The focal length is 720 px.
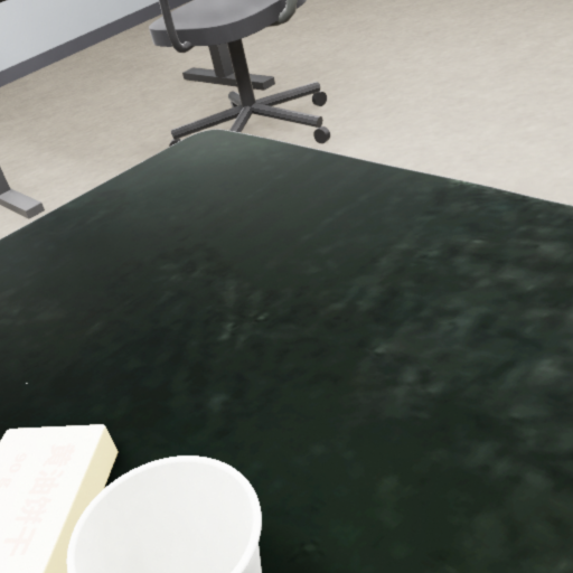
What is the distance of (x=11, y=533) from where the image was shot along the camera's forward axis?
348 millimetres

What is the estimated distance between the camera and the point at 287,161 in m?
0.716

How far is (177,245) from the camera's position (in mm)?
620

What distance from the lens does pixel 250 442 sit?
0.405 meters

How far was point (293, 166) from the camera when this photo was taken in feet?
2.310

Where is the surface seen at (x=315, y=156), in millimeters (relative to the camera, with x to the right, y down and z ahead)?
(26, -126, 713)

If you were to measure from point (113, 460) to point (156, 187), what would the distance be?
0.383 metres

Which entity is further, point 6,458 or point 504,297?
point 504,297

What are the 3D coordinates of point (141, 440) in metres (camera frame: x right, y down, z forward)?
(-0.088, 0.093, 0.423)

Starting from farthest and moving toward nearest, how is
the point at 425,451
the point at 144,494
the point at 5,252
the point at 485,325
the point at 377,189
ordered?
the point at 5,252
the point at 377,189
the point at 485,325
the point at 425,451
the point at 144,494

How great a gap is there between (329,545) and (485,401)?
0.402 ft

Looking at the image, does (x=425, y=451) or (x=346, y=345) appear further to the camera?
(x=346, y=345)

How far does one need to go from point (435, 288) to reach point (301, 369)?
0.370ft

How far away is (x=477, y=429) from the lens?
0.383 meters

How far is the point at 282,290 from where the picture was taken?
1.735 ft

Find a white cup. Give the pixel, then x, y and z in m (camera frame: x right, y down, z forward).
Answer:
(199, 554), at (-0.038, 0.119, 0.308)

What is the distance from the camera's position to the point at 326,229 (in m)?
0.589

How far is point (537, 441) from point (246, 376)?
176mm
